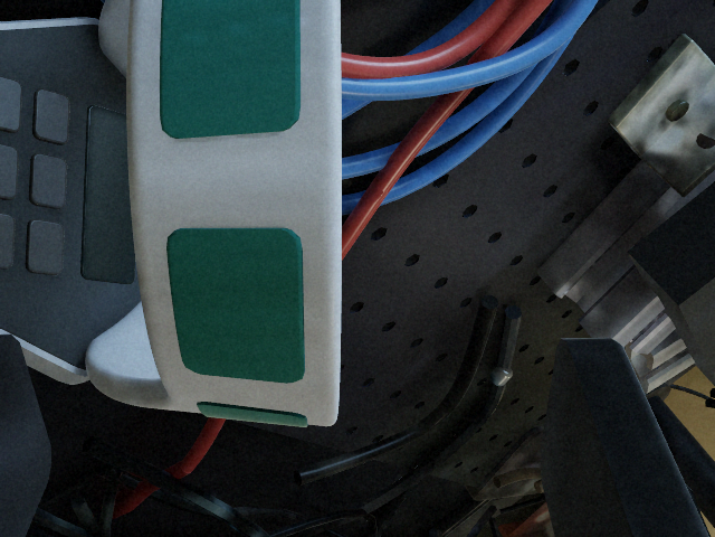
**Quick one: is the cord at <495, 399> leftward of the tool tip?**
No.

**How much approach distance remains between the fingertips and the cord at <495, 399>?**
0.220 metres more.

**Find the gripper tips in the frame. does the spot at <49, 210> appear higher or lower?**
The spot at <49, 210> is higher in the frame.

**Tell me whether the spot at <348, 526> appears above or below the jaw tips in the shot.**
The spot at <348, 526> appears below the jaw tips in the shot.

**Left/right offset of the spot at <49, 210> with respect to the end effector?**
0.049 metres left, more or less.

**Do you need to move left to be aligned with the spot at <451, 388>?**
No.

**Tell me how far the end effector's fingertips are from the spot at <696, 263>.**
Around 0.197 metres to the spot at <696, 263>.

